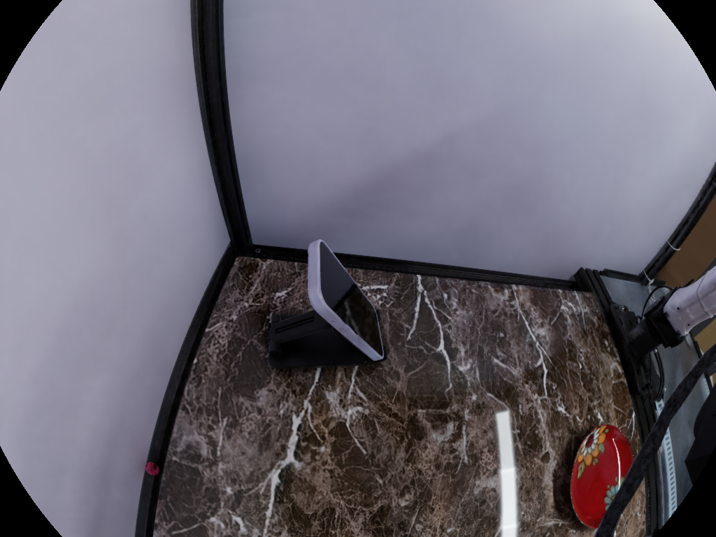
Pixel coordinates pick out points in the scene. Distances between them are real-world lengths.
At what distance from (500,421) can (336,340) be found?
0.235m

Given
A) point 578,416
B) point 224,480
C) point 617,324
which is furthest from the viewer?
point 617,324

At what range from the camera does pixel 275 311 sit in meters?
0.359

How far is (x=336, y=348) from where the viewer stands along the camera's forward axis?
1.054 ft

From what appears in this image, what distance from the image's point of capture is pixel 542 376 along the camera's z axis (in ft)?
1.035

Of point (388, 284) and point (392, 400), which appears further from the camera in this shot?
point (388, 284)

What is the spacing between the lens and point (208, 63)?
23.7 centimetres

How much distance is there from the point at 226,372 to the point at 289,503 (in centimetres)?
17.0

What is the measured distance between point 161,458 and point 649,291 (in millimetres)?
1102

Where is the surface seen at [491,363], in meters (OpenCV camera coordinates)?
(0.182, 0.130, 0.330)

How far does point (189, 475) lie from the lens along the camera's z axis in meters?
0.200

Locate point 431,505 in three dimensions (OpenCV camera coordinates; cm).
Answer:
(7.8, 25.2, 20.9)

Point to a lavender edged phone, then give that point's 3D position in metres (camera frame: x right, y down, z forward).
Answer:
(338,296), at (-0.018, 0.025, 0.242)

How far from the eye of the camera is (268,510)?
0.194 metres

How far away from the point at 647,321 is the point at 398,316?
476mm

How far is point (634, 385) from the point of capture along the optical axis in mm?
278

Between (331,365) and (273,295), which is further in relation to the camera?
(273,295)

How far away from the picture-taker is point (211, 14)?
0.620 feet
